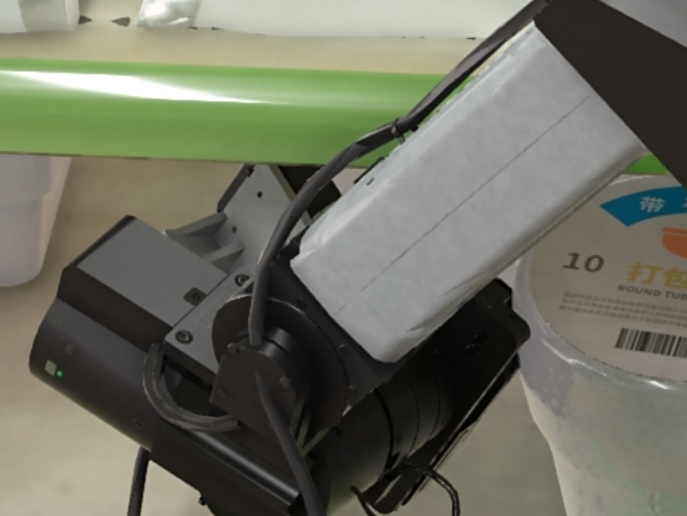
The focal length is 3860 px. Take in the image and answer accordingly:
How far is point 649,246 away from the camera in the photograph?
1.514 metres

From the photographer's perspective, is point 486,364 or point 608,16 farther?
point 486,364

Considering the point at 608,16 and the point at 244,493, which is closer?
the point at 608,16

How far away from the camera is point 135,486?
5.030 ft

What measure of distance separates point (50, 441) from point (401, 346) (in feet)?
1.222

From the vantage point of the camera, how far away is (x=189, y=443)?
4.560ft

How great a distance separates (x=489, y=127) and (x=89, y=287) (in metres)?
0.219

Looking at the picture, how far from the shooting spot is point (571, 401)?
1.471m

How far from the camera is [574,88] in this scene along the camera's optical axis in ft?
3.926

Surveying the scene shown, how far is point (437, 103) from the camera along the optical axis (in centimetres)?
127.7

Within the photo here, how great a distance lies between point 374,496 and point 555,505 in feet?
0.576

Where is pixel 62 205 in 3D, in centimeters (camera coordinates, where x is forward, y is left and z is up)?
(178.0, 12.9, 2.4)

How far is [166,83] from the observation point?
137.1 centimetres

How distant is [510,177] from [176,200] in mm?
555

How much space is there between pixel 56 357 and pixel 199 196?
1.239 ft

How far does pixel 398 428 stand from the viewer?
4.673 feet

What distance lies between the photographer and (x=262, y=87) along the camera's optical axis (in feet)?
4.484

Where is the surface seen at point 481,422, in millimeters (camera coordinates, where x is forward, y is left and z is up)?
(1645, -59, -70)

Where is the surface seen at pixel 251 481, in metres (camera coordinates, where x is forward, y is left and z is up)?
(1.382, 0.033, -0.080)

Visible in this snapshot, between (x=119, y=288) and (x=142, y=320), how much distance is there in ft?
0.047
